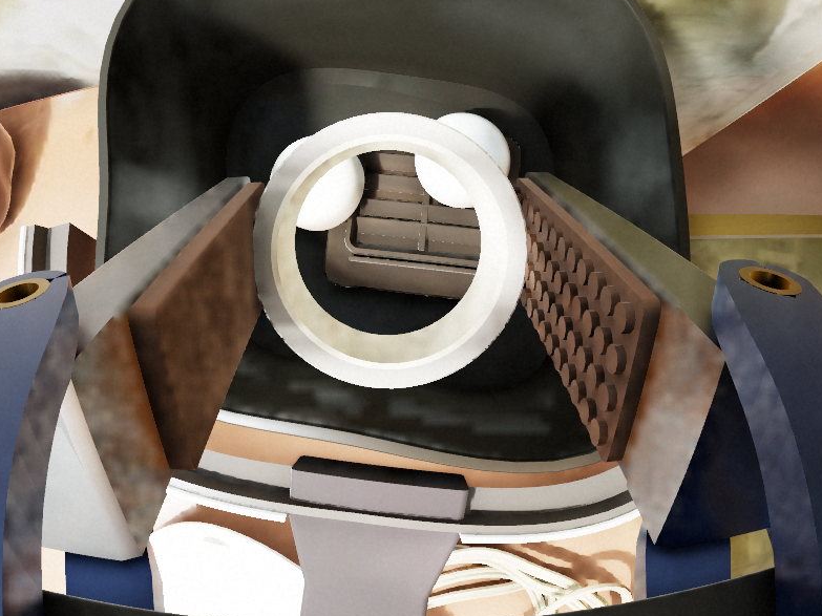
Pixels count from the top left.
**How do I get my jaws over to the coiled white cable at (570, 591)? Need all three directions. Report lengths in cm.**
8.3 centimeters right, 17.4 centimeters down, 3.6 centimeters forward.

